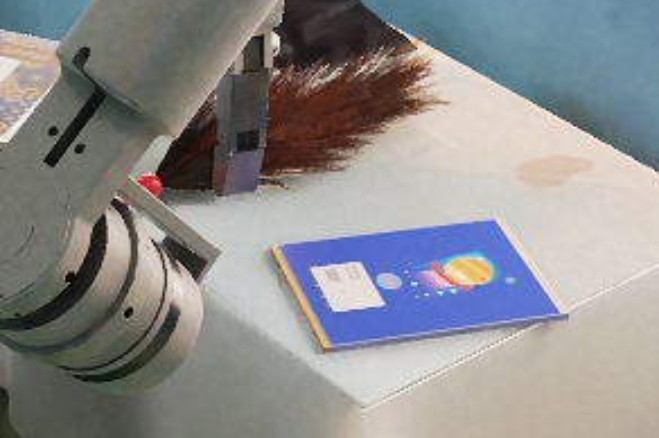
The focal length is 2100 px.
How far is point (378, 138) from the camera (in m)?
2.088
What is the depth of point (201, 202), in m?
1.950
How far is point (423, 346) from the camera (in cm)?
179.0
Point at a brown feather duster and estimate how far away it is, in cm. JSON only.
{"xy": [301, 147], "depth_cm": 196.2}
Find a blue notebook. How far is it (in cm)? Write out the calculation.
Position in the image: (414, 269)
Edges: (296, 299), (537, 267)
Size in the image = √((537 − 296)² + (299 − 267)²) = 243 px
Physical size ≈ 22.6 cm
Depth = focal length × physical size / size in the image = 2100 × 22.6 / 243 = 195.3 cm
